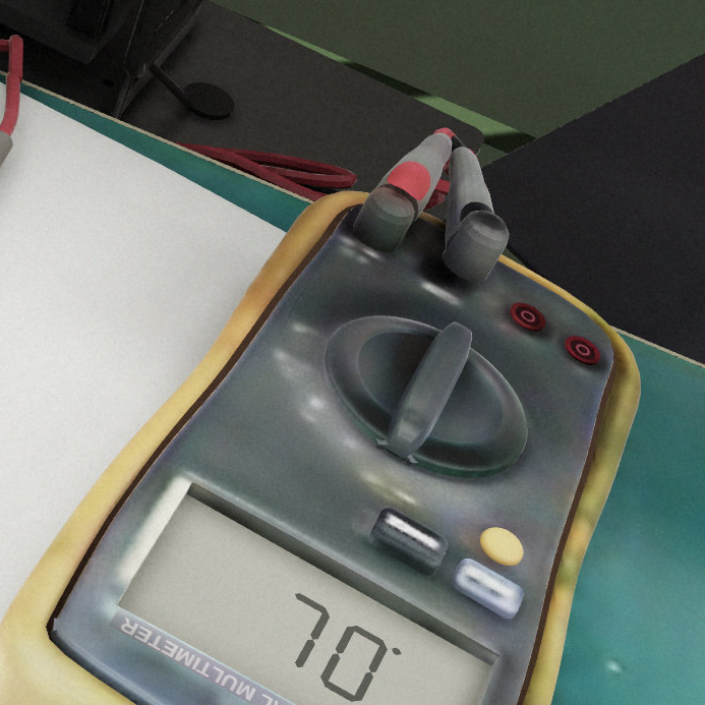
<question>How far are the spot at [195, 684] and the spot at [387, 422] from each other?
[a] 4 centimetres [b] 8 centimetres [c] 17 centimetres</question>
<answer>[b] 8 centimetres</answer>
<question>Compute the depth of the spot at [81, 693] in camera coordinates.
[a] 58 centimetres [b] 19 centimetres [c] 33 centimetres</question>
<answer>[c] 33 centimetres</answer>
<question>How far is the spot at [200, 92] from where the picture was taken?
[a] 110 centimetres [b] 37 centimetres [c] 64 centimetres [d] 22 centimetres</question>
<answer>[a] 110 centimetres</answer>
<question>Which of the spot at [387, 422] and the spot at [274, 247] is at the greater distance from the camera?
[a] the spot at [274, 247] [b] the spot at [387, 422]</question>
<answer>[a] the spot at [274, 247]</answer>
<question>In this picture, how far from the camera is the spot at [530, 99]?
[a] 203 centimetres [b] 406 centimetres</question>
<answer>[a] 203 centimetres</answer>
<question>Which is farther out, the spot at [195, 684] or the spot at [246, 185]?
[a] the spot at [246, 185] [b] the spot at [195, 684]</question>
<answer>[a] the spot at [246, 185]</answer>
